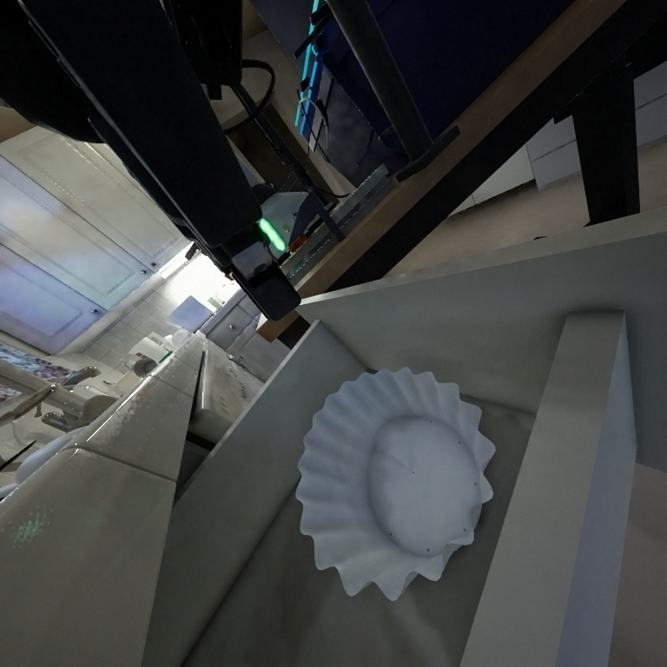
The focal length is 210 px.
Is the cabinet door located at (107, 276) or is the white fluted container located at (422, 511) the farther one from the camera? the cabinet door
How far off is the counter drawer located at (231, 321) from whoever took this picture? Don't use digits. sixty inches
Range to point (227, 406)? Don't use digits. twelve inches
Depth reading at point (330, 482)? Don't use digits. six inches
In this picture, how far from the camera is point (394, 472)? Don't use digits. seven inches
i need the depth for point (258, 450)
Don't use digits. eight inches
Which is at less depth: point (286, 430) or point (433, 295)? point (433, 295)
How far would I have to move to get from the cabinet door located at (107, 276) to the counter drawer located at (231, 321) in a straight line? Don't use digits. thirty-three inches
